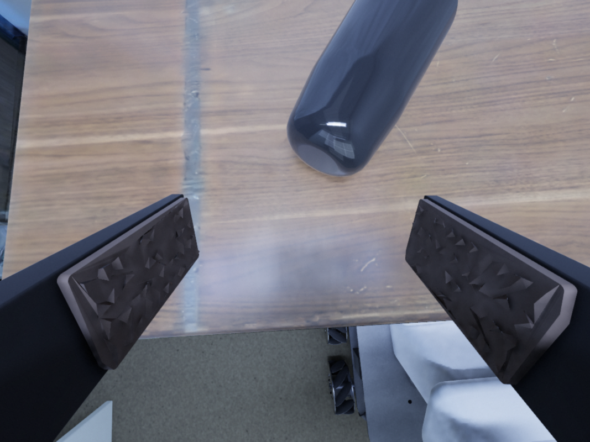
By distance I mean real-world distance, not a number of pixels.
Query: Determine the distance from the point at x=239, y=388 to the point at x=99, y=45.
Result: Roughly 1247 mm.
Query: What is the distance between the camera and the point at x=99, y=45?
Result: Roughly 272 mm from the viewpoint.
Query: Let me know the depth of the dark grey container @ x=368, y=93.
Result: Looks like 168 mm.
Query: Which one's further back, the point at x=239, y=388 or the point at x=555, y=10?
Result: The point at x=239, y=388, by depth.
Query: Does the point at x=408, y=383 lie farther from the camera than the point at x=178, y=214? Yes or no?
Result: Yes
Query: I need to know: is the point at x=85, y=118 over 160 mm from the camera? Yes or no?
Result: Yes
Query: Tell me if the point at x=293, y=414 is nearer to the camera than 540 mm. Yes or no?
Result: No
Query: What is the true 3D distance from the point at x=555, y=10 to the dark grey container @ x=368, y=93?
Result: Around 329 mm, point to point.
